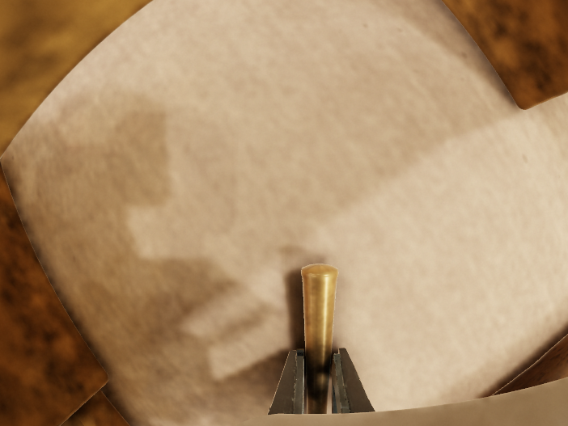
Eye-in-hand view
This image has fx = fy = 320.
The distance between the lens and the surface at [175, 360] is 123 mm.
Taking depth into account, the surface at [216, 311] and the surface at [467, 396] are 120 mm apart.
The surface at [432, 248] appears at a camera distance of 113 mm.
